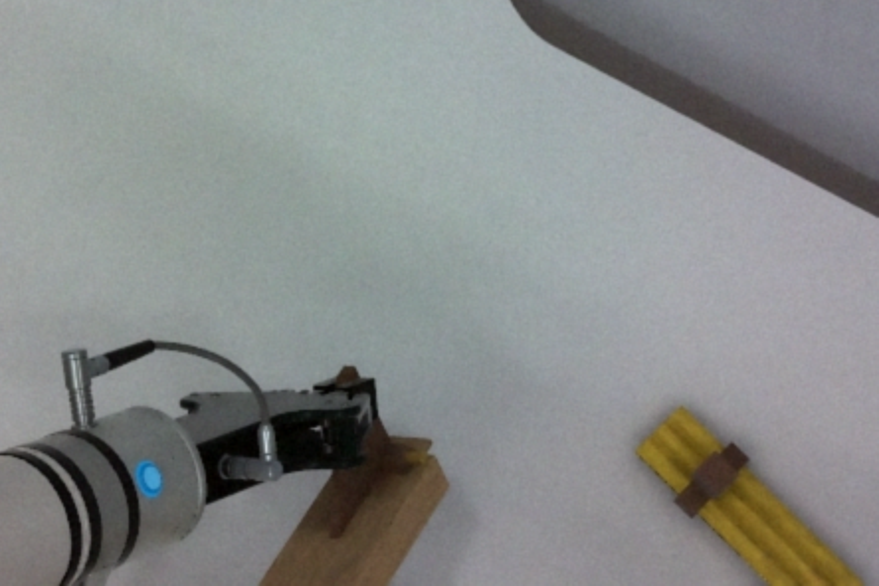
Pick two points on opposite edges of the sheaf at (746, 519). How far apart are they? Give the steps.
Actual size ≈ 3.1 cm
Endpoints: (724, 542), (771, 495)
Size in the image = √((771 - 724)² + (542 - 495)²) = 66 px
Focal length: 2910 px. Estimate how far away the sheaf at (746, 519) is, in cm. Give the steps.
Distance = focal length × actual size / size in the image = 2910 × 3.1 / 66 = 136.7 cm
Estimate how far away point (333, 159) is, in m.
1.434
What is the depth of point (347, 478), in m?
1.262
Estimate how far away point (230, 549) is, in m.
1.389
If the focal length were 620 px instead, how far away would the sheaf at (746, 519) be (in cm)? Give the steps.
Distance = focal length × actual size / size in the image = 620 × 3.1 / 66 = 29.1 cm
